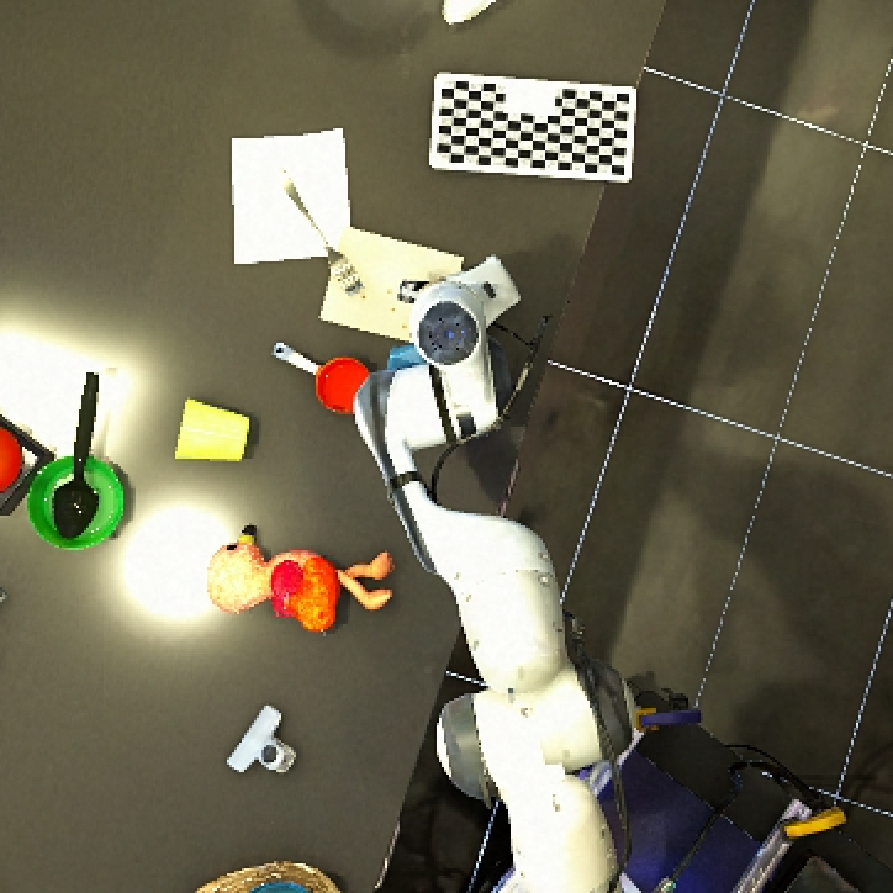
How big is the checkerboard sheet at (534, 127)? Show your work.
Physical size ≈ 27.5 cm
Edge pixels: (431, 120), (633, 134)
Size in pixels = √((633 - 431)² + (134 - 120)²) = 202 px
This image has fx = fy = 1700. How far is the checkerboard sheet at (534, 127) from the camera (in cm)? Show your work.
Depth = focal length · physical size / size in pixels = 1700 · 27.5 / 202 = 231.4 cm
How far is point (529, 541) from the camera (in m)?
1.847
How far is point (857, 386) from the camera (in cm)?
327.5
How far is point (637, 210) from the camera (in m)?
3.268
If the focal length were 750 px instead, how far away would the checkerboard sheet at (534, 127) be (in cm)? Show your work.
Depth = focal length · physical size / size in pixels = 750 · 27.5 / 202 = 102.1 cm
